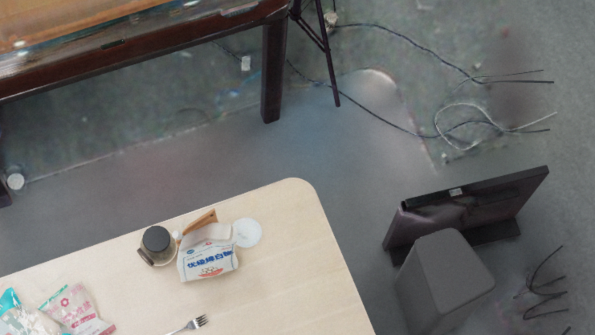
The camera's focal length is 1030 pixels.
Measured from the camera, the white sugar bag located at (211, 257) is 2.34 m away.
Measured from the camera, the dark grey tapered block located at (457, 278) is 2.80 m away.
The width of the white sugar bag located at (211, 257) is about 0.13 m.
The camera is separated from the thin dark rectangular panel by 3.03 m.
